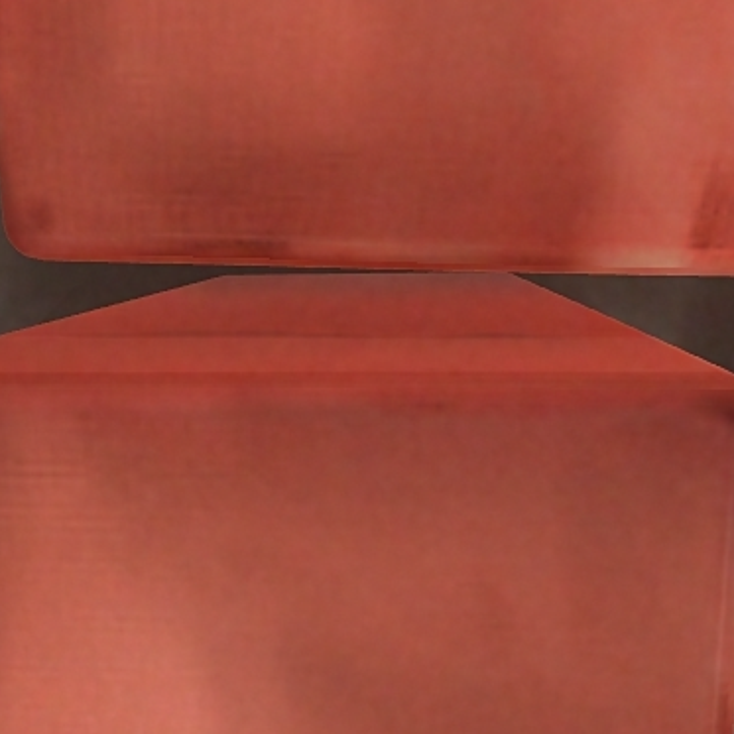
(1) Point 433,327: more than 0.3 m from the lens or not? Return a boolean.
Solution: False
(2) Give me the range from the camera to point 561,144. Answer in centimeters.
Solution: ~9.7 cm
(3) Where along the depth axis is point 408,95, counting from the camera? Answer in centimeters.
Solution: ~9.7 cm
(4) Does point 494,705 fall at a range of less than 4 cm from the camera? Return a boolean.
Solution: False
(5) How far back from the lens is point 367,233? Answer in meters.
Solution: ~0.101 m
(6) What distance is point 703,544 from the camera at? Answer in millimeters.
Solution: ~83 mm
